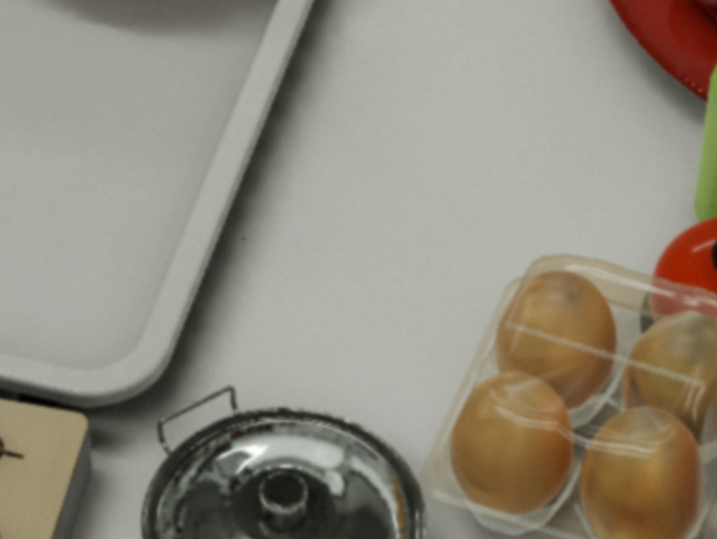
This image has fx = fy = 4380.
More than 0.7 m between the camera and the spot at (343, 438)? yes
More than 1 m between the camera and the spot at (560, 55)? yes
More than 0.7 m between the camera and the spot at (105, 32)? yes
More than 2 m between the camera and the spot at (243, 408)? no
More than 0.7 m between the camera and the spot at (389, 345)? yes
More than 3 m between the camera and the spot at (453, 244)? no
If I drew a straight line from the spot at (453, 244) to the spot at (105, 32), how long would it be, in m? 0.17 m
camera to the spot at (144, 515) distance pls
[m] 1.53 m
